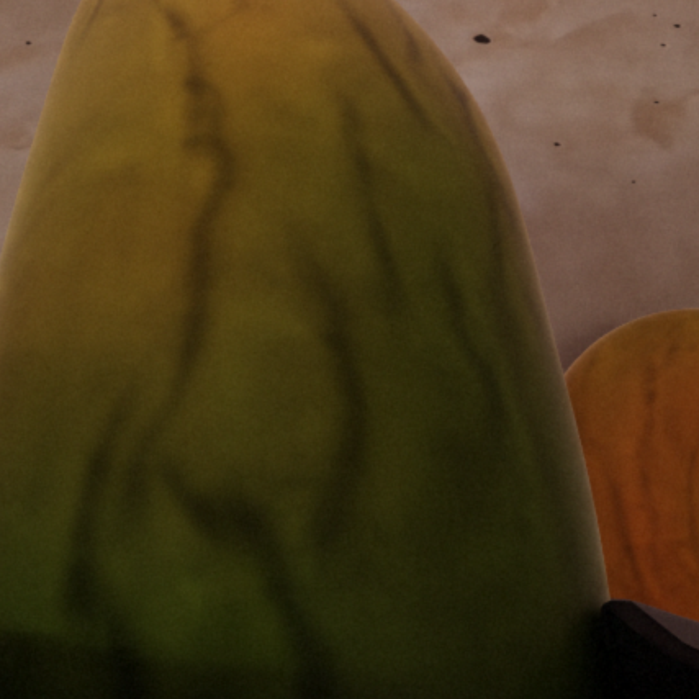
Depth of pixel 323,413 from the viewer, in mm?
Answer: 72
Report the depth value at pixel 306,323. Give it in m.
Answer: 0.076
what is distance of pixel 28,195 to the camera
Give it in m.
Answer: 0.093
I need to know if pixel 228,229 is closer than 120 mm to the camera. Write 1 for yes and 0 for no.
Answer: 1
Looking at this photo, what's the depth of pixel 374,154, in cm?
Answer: 8.9
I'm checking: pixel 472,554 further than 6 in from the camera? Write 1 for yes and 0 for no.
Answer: 0
